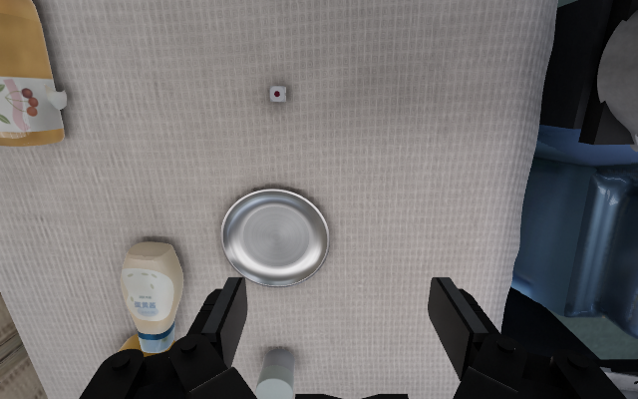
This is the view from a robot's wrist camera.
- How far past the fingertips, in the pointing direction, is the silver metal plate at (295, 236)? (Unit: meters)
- 0.24 m
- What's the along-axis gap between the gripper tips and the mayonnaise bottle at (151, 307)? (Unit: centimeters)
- 20 cm
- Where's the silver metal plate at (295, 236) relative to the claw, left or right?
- Left
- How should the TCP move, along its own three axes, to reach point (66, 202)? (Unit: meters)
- 0.33 m to the left, 0.05 m down, 0.25 m forward
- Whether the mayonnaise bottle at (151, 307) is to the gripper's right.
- Nope
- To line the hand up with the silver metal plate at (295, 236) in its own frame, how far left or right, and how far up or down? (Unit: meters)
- 0.04 m to the left, 0.09 m down
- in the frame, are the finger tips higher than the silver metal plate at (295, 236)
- Nope
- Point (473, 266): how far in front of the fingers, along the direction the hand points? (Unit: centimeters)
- 24 cm
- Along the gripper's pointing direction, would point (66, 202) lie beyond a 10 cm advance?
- Yep
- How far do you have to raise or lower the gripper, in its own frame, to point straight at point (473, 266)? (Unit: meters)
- 0.13 m down
